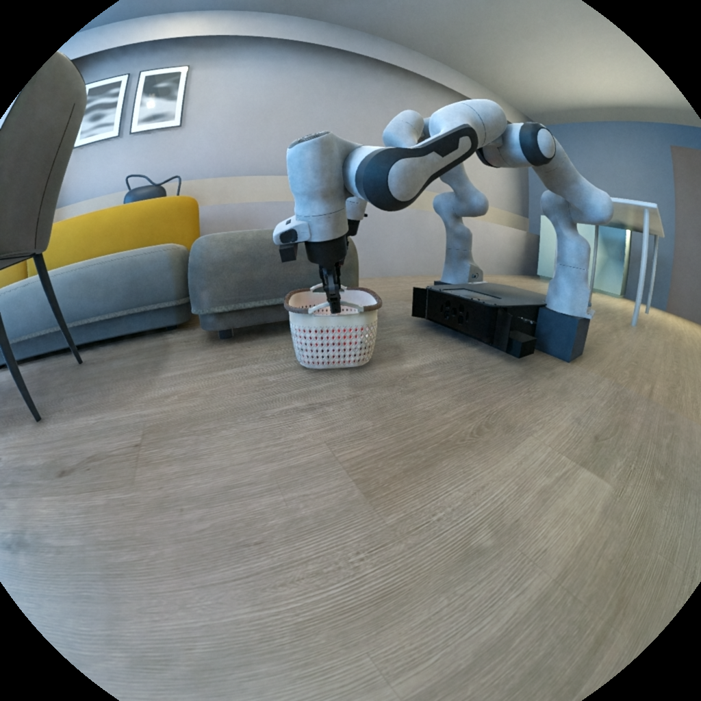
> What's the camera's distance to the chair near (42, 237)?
Approximately 423 mm.
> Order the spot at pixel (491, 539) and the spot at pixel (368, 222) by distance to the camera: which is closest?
The closer one is the spot at pixel (491, 539).
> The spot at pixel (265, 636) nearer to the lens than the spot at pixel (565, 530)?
yes
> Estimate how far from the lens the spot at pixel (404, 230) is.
It's 2292 mm away.
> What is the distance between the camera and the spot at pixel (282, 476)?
The depth is 361 mm.
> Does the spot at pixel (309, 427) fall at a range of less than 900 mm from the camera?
yes
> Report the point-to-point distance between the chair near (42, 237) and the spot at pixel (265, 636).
I'd say 992 mm.
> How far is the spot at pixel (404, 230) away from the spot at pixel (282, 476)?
Straight line: 2339 mm.
